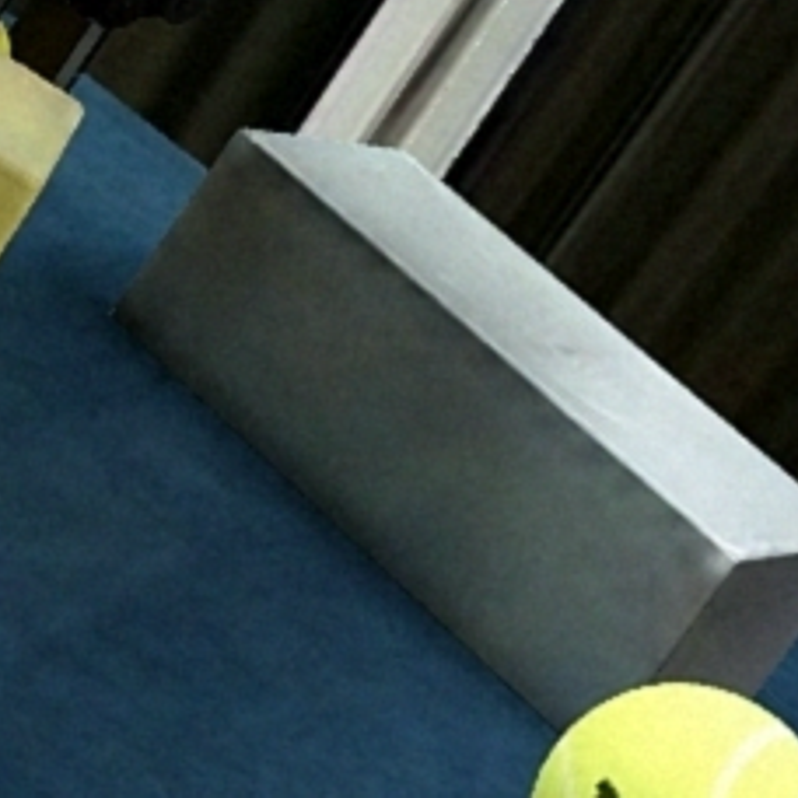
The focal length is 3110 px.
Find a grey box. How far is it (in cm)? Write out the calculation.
Location: (271, 320)
Opposite edges: (190, 196), (765, 682)
Span in the image = √((765 - 190)² + (682 - 196)²) = 753 px
Physical span ≈ 19.9 cm
Depth = focal length × physical span / span in the image = 3110 × 19.9 / 753 = 82.2 cm
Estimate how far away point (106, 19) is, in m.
0.808
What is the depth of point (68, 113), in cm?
72.9
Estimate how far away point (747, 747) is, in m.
0.646
